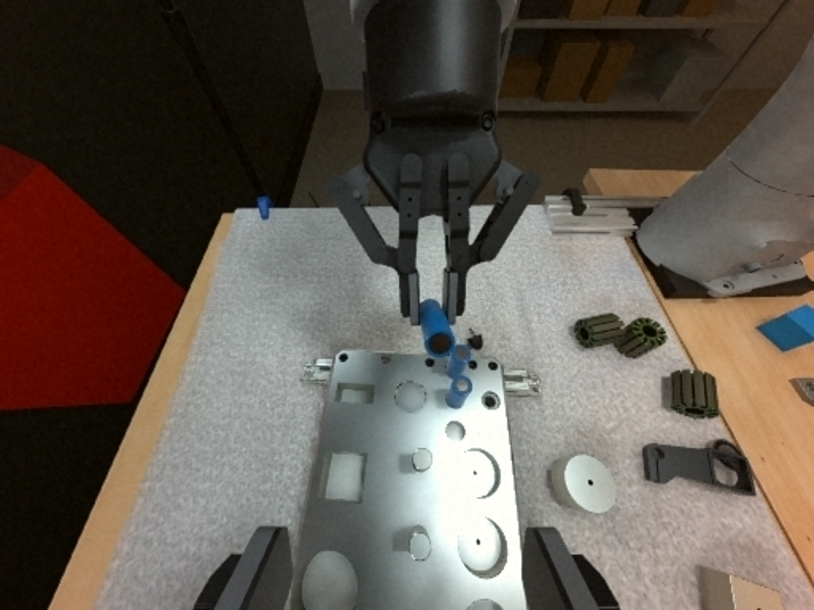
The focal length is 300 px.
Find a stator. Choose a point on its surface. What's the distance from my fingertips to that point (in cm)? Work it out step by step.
Where the fingertips would meet: pixel (406, 552), depth ≈ 8.1 cm
Stator: pixel (684, 388), depth ≈ 33.4 cm
Ahead = object depth - fingertip depth = 33.4 - 8.1 = 25.3 cm
Right of the fingertips ≈ 31.3 cm
Down from the fingertips ≈ 2.6 cm
Distance = sqrt(ahead^2 + right^2 + down^2) = sqrt(25.3^2 + 31.3^2 + 2.6^2) = 40.3 cm
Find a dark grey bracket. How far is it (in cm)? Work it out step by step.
Location: (695, 459)
Edges: (697, 482), (702, 448)
Size in the image = sqrt((702 - 697)^2 + (482 - 448)^2) = 34 px
Real size ≈ 3.6 cm
Distance = focal length * real size / size in the image = 300 * 3.6 / 34 = 31.8 cm
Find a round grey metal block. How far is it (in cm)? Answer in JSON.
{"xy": [587, 472], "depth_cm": 29.1}
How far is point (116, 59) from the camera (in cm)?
66.5
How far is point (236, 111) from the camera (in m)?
1.134
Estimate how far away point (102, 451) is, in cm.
62.9
